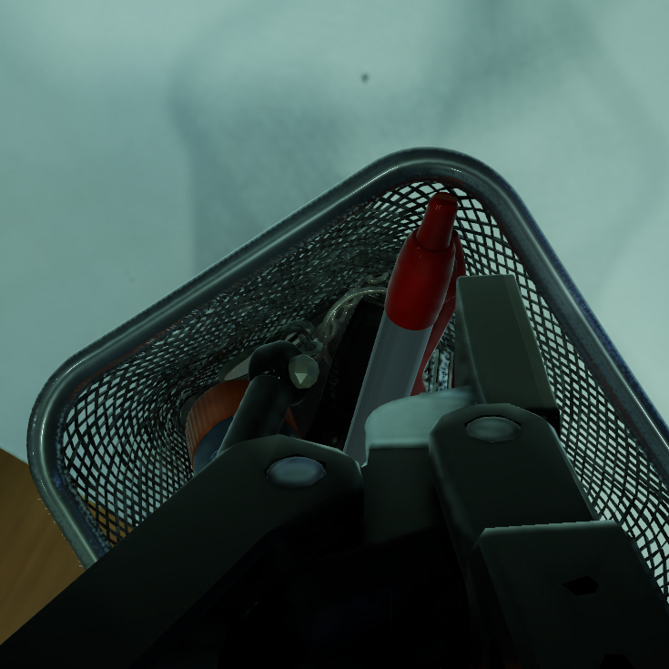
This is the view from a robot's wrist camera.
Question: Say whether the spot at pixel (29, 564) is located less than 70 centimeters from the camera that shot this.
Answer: No

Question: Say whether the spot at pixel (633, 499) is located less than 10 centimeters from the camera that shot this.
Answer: No

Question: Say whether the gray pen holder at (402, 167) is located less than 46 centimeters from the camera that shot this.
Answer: Yes

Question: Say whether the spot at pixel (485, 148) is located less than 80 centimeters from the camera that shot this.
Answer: Yes

